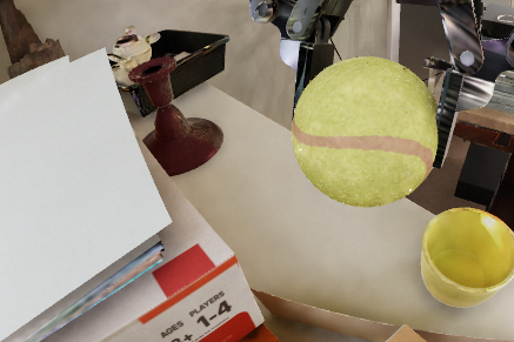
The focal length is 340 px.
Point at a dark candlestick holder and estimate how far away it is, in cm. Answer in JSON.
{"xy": [171, 142], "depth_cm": 29.6}
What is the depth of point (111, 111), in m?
0.135
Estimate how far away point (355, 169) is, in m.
0.114
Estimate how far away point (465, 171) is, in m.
1.409
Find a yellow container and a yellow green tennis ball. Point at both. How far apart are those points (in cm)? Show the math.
Yellow container: pixel (474, 243), depth ≈ 19.2 cm
Yellow green tennis ball: pixel (367, 100), depth ≈ 11.1 cm
Difference across the image ≈ 11.8 cm
Depth difference = 19.2 - 11.1 = 8.1 cm
Total distance = sqrt(difference across the image^2 + depth difference^2) = sqrt(11.8^2 + 8.1^2) = 14.3 cm
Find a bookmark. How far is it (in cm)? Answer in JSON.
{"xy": [275, 307], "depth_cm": 15.7}
